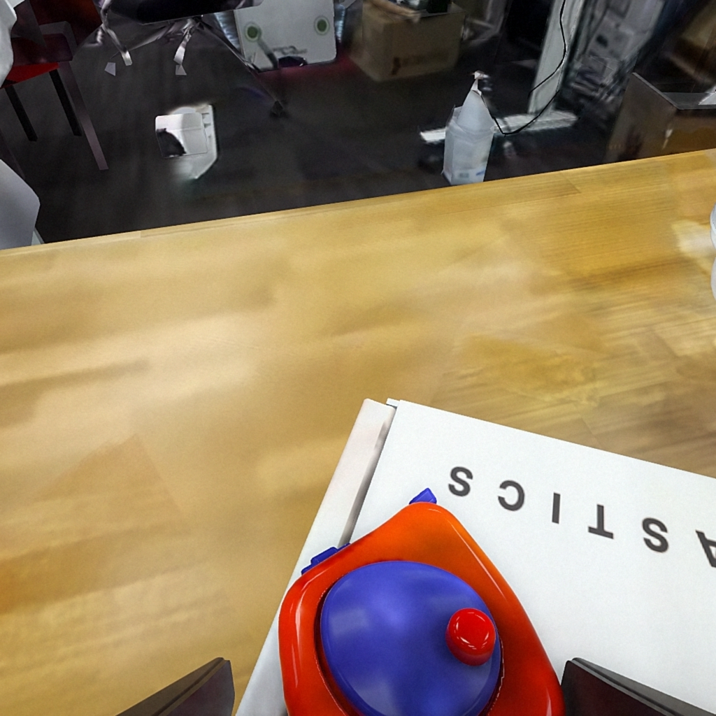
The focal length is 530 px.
Which is the shorter reach from the fingertips, pixel (49, 277) or pixel (327, 375)? Use a full sentence.

Of pixel (49, 277) and pixel (327, 375), the manipulator's fingertips sit nearer to pixel (327, 375).

How much more must the gripper move forward for its fingers to be level with pixel (103, 654), in millimeters? Use a full sentence.

Along the gripper's pointing direction, pixel (103, 654) lies ahead of the fingertips by 85 millimetres.

Could you tell me how far to the left or right pixel (103, 654) is from the fingers, in millimeters? Use a full sentence.

To be in line with pixel (103, 654), the fingertips should slide 117 millimetres to the left.

